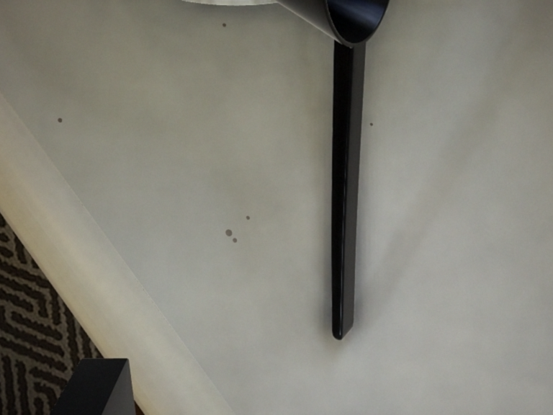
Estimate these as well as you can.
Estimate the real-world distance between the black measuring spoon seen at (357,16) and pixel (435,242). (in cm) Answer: Approximately 6.7 cm.
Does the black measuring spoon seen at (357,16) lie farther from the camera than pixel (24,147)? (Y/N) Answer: N.
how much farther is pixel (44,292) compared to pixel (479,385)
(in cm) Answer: Approximately 91.8 cm.
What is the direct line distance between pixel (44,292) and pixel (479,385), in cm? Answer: Approximately 102.5 cm.
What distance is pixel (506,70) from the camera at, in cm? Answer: Approximately 17.7 cm.
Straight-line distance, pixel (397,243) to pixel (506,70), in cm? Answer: Approximately 5.9 cm.
